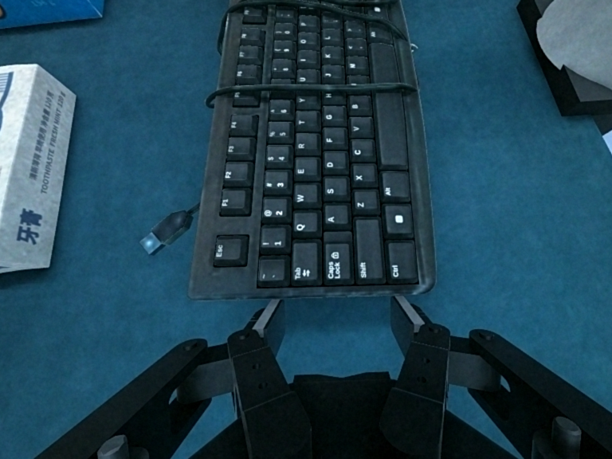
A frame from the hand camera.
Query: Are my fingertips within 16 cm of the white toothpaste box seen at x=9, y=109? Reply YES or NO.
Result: NO
